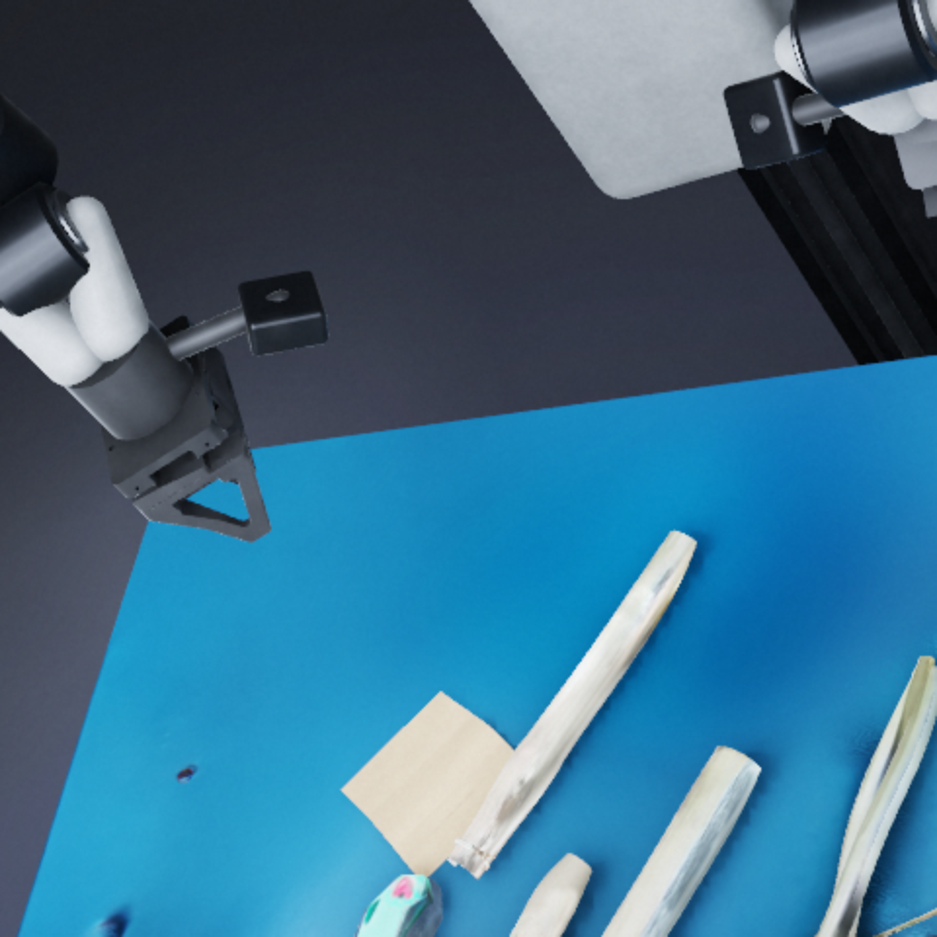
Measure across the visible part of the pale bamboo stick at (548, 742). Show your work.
Physical size ≈ 22.3 cm
Edges: (464, 867), (688, 536)
Apparent size = √((688 − 464)² + (867 − 536)²) = 400 px
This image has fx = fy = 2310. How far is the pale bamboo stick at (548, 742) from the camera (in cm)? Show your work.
Distance = focal length × physical size / apparent size = 2310 × 22.3 / 400 = 128.8 cm
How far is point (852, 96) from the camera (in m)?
0.988
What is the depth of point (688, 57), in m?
1.437
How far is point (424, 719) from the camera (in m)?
1.344
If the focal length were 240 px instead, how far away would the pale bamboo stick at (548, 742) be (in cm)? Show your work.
Distance = focal length × physical size / apparent size = 240 × 22.3 / 400 = 13.4 cm
